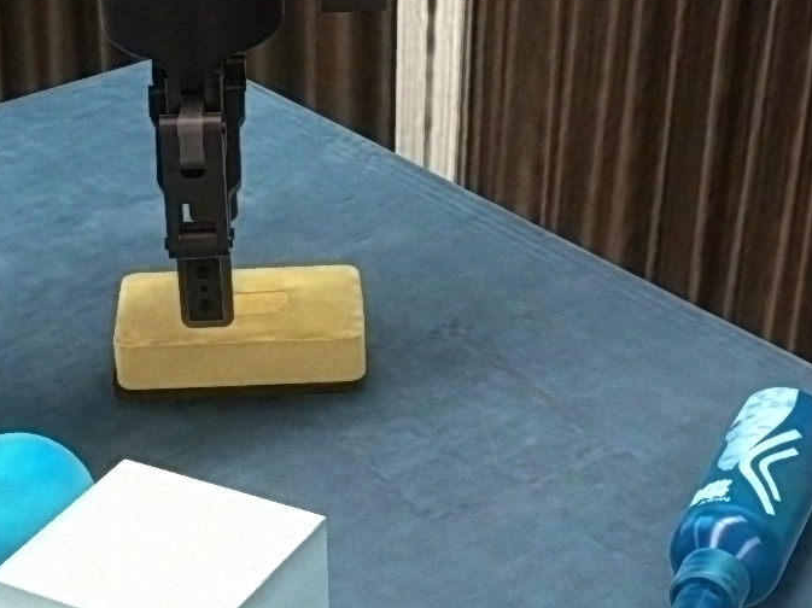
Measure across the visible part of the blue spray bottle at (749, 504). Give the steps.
Physical span ≈ 4.1 cm
Edges: (702, 480), (802, 531)
Span in the image = √((802 − 702)² + (531 − 480)²) = 112 px
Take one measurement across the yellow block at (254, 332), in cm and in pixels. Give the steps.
Physical span ≈ 10.9 cm
Edges: (113, 338), (364, 328)
Span in the image = √((364 − 113)² + (338 − 328)²) = 251 px
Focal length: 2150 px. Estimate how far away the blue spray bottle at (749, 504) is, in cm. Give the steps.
Depth = focal length × physical span ÷ span in the image = 2150 × 4.1 ÷ 112 = 78.7 cm
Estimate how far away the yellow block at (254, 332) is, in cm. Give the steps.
Depth = focal length × physical span ÷ span in the image = 2150 × 10.9 ÷ 251 = 93.4 cm
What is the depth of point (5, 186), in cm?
114.5
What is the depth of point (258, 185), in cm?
113.2
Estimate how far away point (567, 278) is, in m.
1.026
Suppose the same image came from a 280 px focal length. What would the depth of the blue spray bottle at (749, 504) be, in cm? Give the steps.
Depth = focal length × physical span ÷ span in the image = 280 × 4.1 ÷ 112 = 10.2 cm
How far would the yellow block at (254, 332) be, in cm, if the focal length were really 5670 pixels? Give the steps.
Depth = focal length × physical span ÷ span in the image = 5670 × 10.9 ÷ 251 = 246.2 cm
